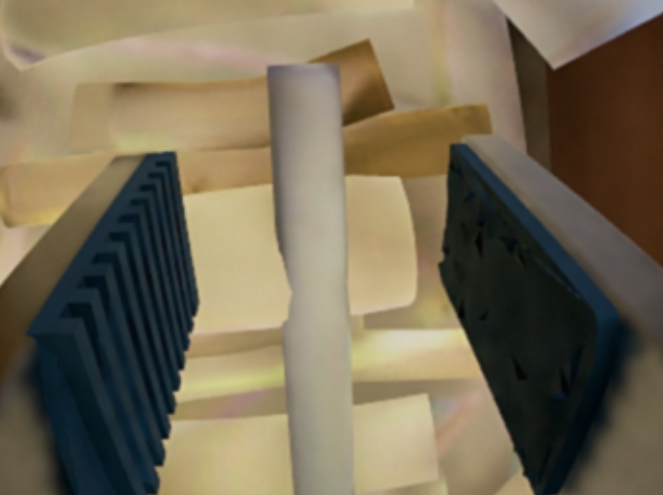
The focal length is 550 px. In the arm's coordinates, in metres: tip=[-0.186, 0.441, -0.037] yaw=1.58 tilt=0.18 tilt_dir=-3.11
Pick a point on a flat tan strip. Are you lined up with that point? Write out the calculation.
Flat tan strip: pixel (200, 104)
Going straight down, the gripper lands at: (307, 177)
Gap right in the picture ≈ -0.023 m
Gap up in the picture ≈ 0.015 m
Picture right, in the arm's axes = (cos(yaw), sin(yaw)) = (cos(1.58), sin(1.58)) = (-0.009, 1.000)
Picture up, in the arm's axes = (-sin(yaw), cos(yaw)) = (-1.000, -0.009)
Move = gap right · picture right + gap up · picture up = -0.023 · (-0.009, 1.000) + 0.015 · (-1.000, -0.009) = (-0.015, -0.023) m
Goal = tip + move = (-0.186, 0.441) + (-0.015, -0.023) = (-0.201, 0.418) m
Distance to move = √((-0.015)² + (-0.023)²) = 0.027 m
Lined up (within 0.02 m)? 0.027 ≥ 0.02, so no
